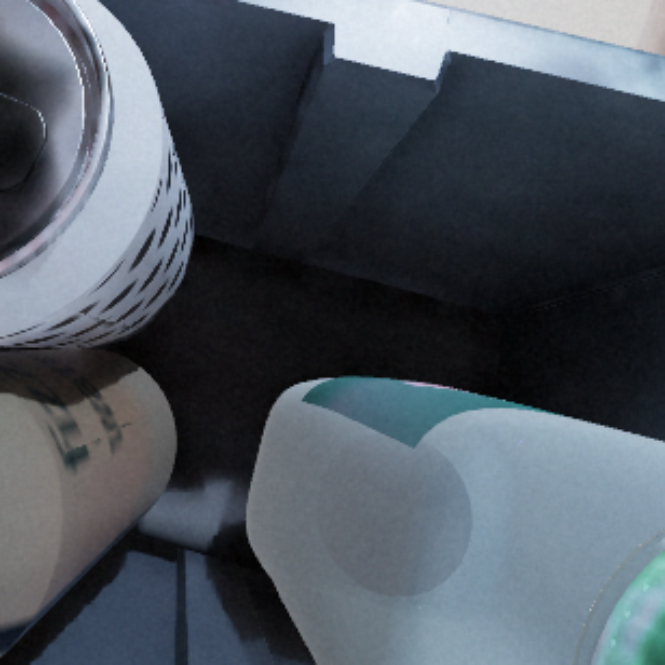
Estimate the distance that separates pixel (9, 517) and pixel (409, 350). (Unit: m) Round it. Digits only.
0.21
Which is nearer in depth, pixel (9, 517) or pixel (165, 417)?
pixel (9, 517)
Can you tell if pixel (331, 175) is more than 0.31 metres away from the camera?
Nope.
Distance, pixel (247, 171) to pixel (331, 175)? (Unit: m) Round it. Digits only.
0.04
